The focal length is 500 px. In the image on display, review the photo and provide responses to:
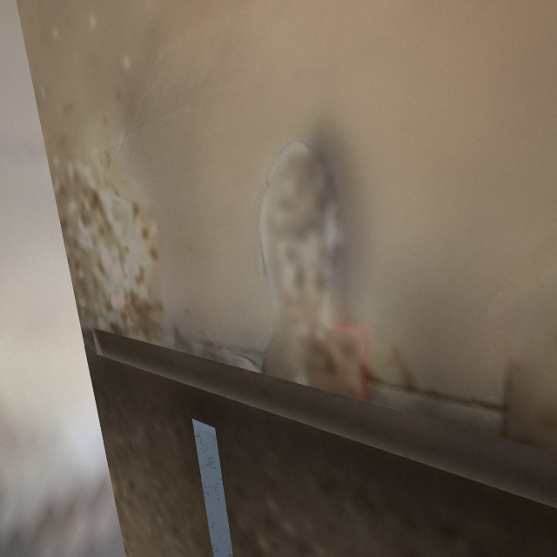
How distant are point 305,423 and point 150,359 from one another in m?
0.18

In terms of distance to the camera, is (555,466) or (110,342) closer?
(555,466)

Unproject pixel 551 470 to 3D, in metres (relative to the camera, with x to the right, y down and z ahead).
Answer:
(0.131, 0.092, 0.240)

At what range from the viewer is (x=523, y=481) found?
0.25 m

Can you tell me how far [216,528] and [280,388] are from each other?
189mm

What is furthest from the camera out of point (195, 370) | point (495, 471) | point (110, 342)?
point (110, 342)

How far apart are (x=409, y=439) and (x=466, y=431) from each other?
0.04 meters

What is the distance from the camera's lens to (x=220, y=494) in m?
0.44

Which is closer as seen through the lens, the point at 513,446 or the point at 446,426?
the point at 513,446

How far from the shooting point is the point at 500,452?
0.26 m

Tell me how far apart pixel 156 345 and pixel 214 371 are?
0.08 meters

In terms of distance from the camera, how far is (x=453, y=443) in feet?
0.89

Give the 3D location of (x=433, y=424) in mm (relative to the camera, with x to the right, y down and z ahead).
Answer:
(86, 81, 277)

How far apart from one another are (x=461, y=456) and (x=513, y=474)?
2.6cm

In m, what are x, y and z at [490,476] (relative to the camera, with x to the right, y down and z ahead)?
(0.111, 0.104, 0.262)

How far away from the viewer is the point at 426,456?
0.28 meters

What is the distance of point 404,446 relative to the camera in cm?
29.4

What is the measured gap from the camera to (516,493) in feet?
0.83

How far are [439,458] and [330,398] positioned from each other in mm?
75

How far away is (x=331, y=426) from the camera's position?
0.33 meters

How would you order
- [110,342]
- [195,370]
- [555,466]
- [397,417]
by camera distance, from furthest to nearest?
[110,342]
[195,370]
[397,417]
[555,466]

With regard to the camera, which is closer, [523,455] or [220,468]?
[523,455]

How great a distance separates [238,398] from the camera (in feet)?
1.27
